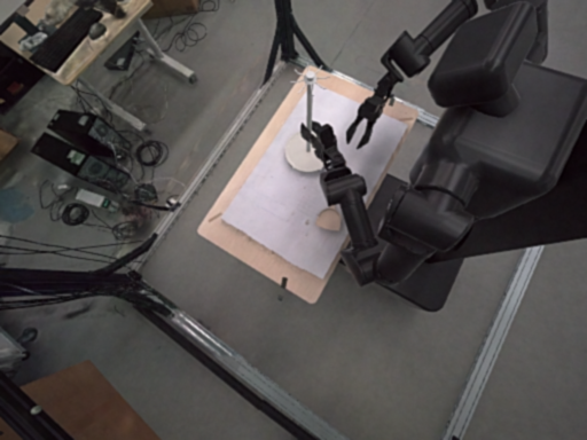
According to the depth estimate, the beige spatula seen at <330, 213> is 105.9 centimetres from the camera.
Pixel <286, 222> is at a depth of 106.9 centimetres.
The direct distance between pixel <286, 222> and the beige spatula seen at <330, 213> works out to 19.2 centimetres.
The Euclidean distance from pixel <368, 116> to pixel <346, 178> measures 33.6 centimetres.
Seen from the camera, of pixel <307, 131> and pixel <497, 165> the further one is pixel <307, 131>.
